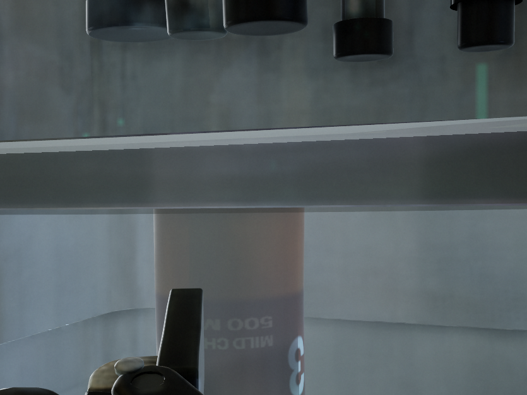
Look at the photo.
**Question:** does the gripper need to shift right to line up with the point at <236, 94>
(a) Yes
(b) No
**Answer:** b

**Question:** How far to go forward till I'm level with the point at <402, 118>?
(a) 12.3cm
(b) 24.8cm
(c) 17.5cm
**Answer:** b

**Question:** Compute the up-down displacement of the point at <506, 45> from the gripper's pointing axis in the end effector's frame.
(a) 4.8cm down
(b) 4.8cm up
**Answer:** b

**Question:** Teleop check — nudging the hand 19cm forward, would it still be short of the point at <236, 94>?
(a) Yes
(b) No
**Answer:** a

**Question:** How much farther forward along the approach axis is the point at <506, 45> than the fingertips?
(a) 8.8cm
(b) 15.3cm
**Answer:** b

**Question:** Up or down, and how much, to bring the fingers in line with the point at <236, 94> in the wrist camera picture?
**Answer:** 0.7cm up.

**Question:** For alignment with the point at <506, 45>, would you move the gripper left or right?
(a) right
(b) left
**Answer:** a

